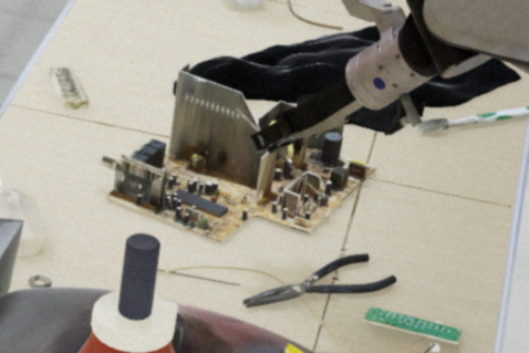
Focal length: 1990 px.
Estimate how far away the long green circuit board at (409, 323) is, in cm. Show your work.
True size ≈ 9.5 cm
Edge pixels: (366, 313), (460, 336)
Size in pixels = √((460 − 366)² + (336 − 313)²) = 97 px
Distance from the camera = focal length × true size ÷ size in pixels = 1990 × 9.5 ÷ 97 = 194.9 cm
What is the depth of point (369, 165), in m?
2.25
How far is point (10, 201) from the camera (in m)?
2.08
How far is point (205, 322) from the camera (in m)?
1.71
